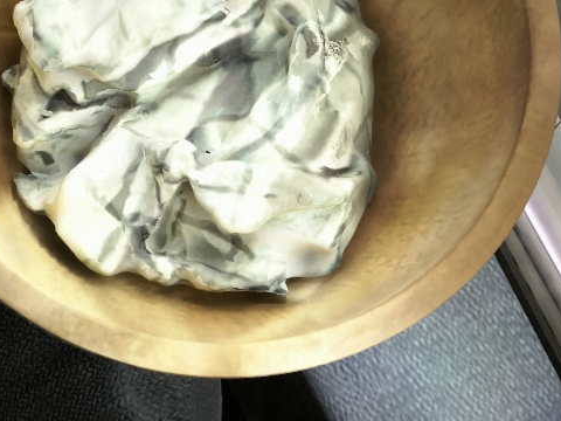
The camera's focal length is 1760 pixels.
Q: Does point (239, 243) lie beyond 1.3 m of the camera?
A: No.
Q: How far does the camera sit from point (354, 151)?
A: Roughly 0.860 m.
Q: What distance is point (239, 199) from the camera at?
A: Roughly 0.821 m.
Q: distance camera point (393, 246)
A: Roughly 0.843 m.
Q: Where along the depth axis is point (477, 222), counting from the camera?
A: Roughly 0.771 m.
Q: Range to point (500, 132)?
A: Roughly 0.816 m.
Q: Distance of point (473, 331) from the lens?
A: Roughly 0.926 m.
